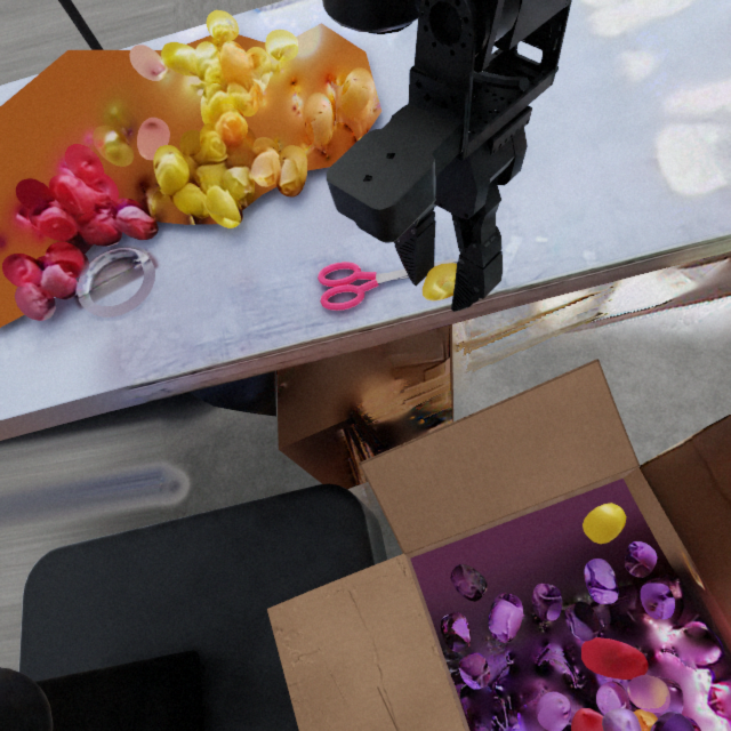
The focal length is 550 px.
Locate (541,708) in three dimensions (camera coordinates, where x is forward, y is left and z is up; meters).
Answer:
(0.599, -0.192, -0.374)

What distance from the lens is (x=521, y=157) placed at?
1.209 ft

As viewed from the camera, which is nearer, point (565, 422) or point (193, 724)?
point (565, 422)

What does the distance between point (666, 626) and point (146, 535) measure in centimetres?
79.6

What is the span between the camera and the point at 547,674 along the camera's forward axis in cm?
63.5

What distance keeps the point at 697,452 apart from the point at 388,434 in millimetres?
545

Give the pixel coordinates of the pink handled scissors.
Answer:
(372,275)

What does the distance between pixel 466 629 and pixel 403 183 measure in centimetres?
54.2

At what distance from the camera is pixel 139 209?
0.674 metres

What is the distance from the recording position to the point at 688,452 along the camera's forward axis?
59.5 centimetres

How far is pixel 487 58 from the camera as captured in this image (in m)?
0.282

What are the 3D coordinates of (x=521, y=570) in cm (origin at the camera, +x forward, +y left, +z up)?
(68.6, -19.4, -25.6)

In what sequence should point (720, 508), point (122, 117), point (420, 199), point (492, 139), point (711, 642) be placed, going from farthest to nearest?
point (122, 117), point (711, 642), point (720, 508), point (492, 139), point (420, 199)

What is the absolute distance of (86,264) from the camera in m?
0.649

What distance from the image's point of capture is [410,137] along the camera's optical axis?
0.307m

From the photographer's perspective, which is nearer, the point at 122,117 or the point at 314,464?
the point at 122,117

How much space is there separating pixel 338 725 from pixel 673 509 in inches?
16.72

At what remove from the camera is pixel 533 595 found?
64.6 cm
